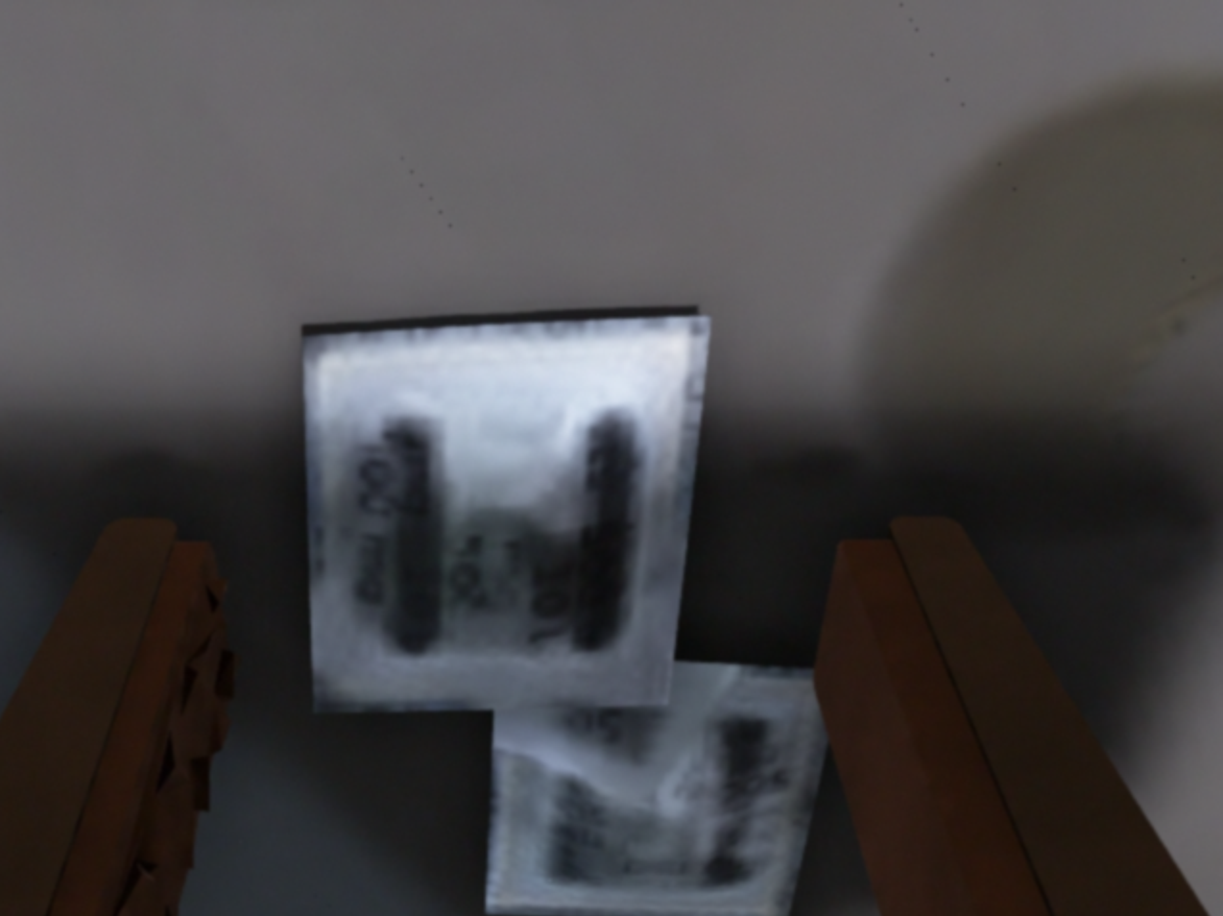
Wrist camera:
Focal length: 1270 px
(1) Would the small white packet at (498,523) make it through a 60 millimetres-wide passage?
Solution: Yes
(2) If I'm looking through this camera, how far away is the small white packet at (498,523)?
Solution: The small white packet at (498,523) lies at roughly 84 millimetres from the camera.
